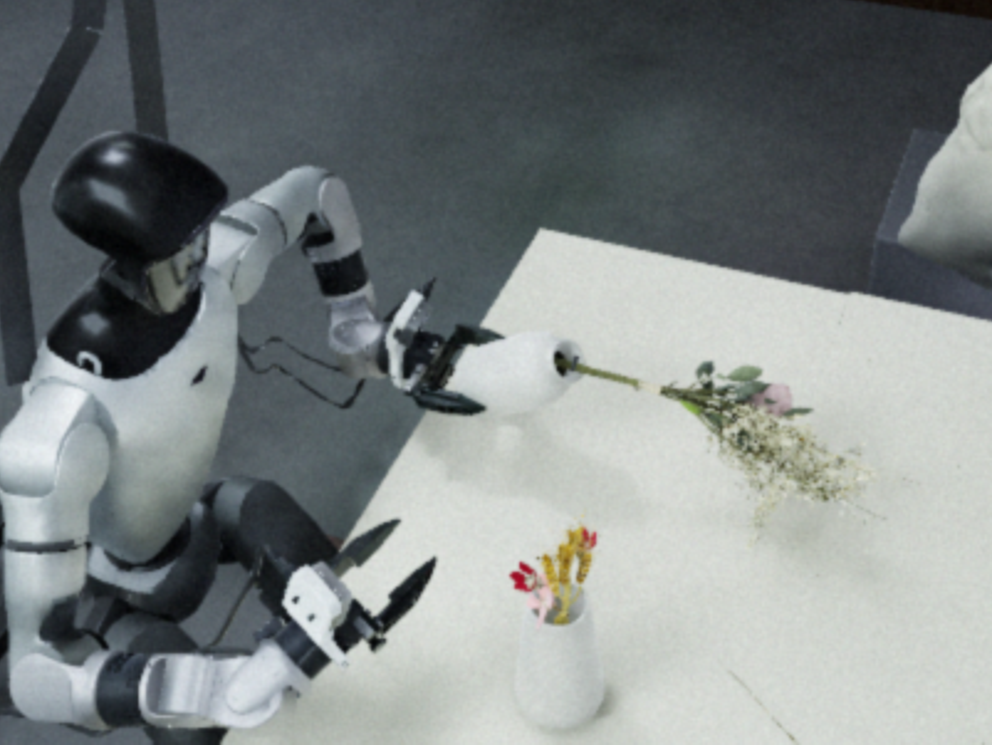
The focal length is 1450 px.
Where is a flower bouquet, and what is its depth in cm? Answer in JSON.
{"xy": [760, 404], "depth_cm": 145.4}
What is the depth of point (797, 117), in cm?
333.6
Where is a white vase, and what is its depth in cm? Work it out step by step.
Position in the image: (481, 379)
Edge pixels: (510, 336), (529, 410)
Size in pixels = sqrt((529 - 510)**2 + (410 - 336)**2) = 76 px
True size ~ 7.8 cm
Distance = focal length * true size / size in pixels = 1450 * 7.8 / 76 = 148.8 cm
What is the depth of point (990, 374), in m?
1.629
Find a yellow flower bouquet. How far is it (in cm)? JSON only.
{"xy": [545, 590], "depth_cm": 122.9}
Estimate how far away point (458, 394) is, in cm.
150.8
